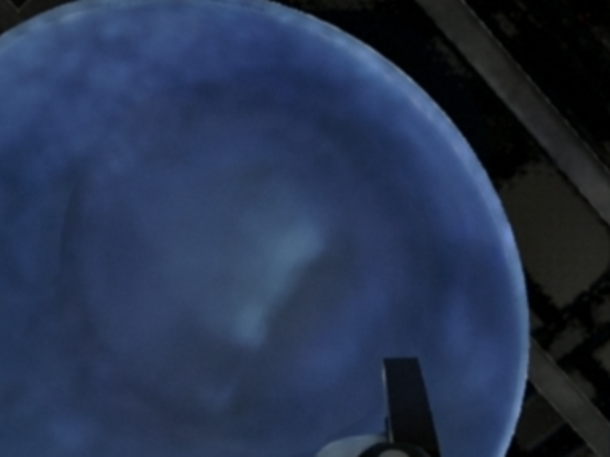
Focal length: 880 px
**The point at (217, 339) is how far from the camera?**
roughly 0.287 meters

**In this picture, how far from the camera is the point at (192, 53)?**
roughly 0.253 meters

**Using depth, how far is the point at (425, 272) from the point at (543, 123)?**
roughly 0.057 meters

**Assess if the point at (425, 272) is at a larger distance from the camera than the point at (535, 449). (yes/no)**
no

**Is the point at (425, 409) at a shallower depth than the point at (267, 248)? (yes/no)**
yes

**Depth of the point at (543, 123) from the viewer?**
roughly 0.260 meters

